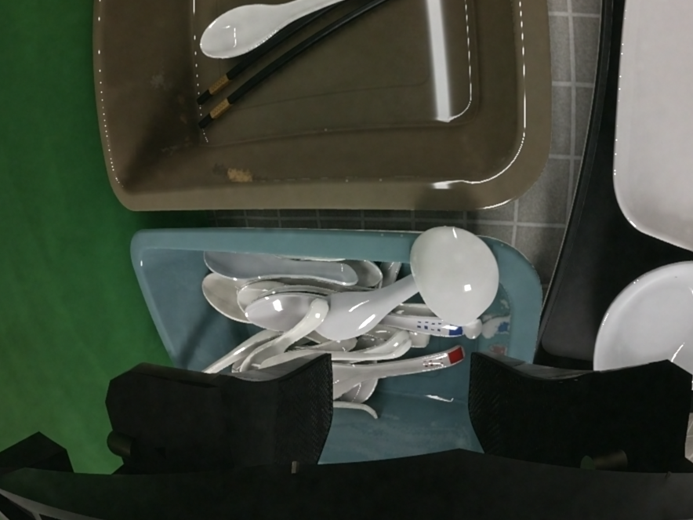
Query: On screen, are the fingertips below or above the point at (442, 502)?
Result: above
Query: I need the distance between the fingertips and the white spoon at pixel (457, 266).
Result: 5.3 cm
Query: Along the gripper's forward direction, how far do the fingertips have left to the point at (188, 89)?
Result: 13.7 cm
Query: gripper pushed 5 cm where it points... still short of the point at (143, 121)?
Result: yes
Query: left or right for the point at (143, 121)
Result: left
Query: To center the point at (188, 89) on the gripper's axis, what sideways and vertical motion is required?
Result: 18.3 cm left, 18.3 cm up
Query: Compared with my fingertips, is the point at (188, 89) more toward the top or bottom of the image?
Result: top
